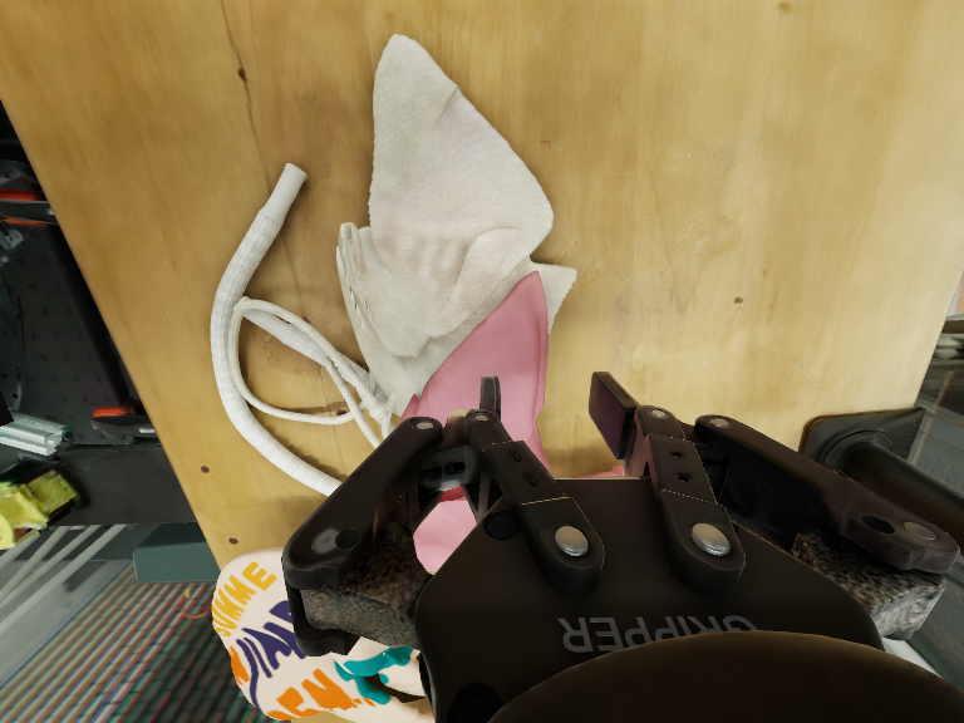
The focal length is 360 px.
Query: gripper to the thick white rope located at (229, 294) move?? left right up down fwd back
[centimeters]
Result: left by 19.3 cm, up by 3.1 cm, forward by 8.6 cm
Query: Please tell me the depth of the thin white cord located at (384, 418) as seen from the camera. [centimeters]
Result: ~24.1 cm
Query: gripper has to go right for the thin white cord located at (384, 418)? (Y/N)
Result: N
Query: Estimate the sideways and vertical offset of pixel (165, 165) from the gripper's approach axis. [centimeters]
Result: left by 22.2 cm, up by 10.7 cm
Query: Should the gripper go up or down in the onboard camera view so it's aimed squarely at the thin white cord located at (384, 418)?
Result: down
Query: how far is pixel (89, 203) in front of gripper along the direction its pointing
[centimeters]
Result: ~10.0 cm
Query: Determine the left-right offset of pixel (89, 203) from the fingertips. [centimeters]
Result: left by 27.6 cm
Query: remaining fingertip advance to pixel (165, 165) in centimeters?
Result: ~10.0 cm
